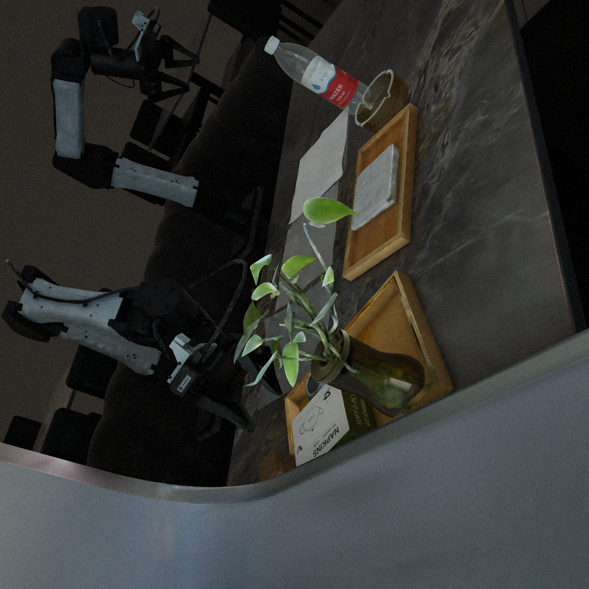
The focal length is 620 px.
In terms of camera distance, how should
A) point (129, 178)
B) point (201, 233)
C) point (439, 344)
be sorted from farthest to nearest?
point (201, 233), point (129, 178), point (439, 344)

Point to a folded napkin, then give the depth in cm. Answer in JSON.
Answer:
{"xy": [374, 198], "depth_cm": 96.4}

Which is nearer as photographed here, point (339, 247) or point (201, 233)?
point (339, 247)

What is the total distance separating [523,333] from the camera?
24.27 inches

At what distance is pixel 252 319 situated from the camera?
0.68m

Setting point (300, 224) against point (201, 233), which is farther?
point (201, 233)

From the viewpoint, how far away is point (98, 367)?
8.464ft

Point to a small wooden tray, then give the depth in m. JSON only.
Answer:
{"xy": [383, 244], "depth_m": 0.894}

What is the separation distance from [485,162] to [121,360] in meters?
0.73

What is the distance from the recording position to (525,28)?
2188 millimetres

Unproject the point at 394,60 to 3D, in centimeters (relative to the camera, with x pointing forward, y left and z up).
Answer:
(119.0, -19.2, 45.2)

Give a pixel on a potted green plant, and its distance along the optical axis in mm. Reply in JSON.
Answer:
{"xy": [386, 375], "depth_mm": 689}

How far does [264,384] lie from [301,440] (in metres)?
0.09

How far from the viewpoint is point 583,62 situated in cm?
184.6

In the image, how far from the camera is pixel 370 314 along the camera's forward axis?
859 millimetres

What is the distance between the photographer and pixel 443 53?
3.347ft

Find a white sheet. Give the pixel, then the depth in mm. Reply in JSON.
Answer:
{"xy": [318, 164], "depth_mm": 1317}

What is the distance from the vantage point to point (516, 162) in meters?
0.74

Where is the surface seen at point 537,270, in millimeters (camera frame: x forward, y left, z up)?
(635, -250, 24)

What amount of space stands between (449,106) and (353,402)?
478mm

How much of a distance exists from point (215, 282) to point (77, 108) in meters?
0.98
